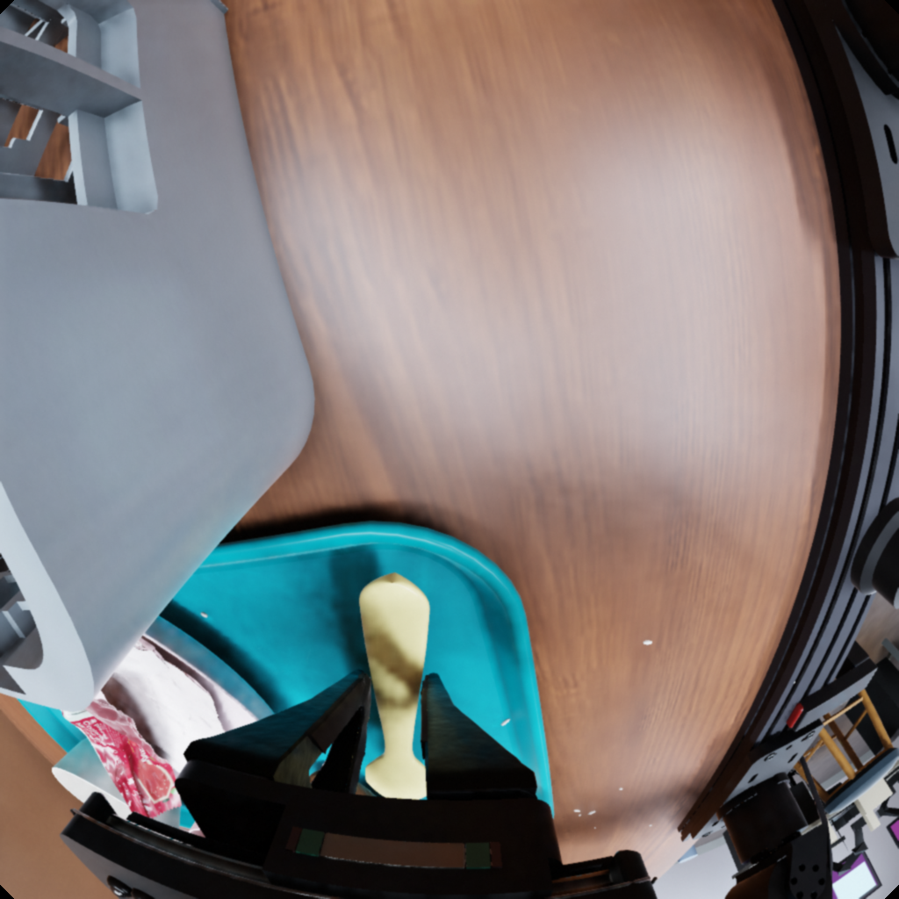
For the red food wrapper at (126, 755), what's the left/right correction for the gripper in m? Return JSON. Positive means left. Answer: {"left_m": 0.170}
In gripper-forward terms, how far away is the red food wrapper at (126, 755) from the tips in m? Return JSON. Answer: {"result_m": 0.006}
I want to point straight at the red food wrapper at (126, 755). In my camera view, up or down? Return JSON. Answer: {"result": "down"}
